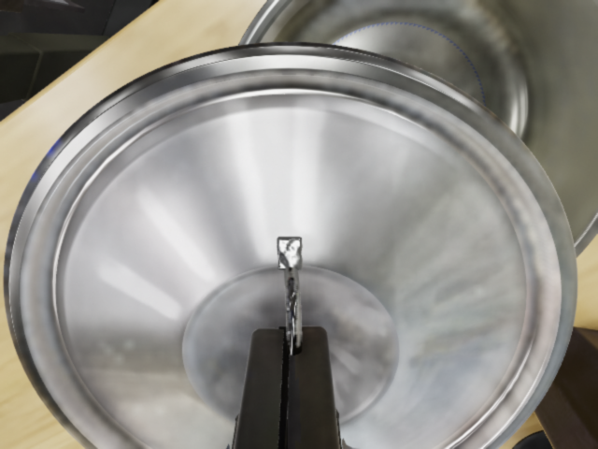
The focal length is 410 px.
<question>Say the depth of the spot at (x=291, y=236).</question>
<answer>7.6 centimetres</answer>
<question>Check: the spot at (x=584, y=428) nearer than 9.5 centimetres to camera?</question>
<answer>no</answer>
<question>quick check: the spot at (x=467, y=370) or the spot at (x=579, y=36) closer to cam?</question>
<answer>the spot at (x=467, y=370)</answer>
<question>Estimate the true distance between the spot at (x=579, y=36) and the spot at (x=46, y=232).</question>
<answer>14.7 centimetres</answer>
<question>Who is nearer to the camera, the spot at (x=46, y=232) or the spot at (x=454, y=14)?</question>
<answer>the spot at (x=46, y=232)</answer>
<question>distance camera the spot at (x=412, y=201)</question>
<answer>7.7 centimetres</answer>
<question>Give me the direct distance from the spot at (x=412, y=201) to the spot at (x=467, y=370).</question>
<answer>4.5 centimetres</answer>
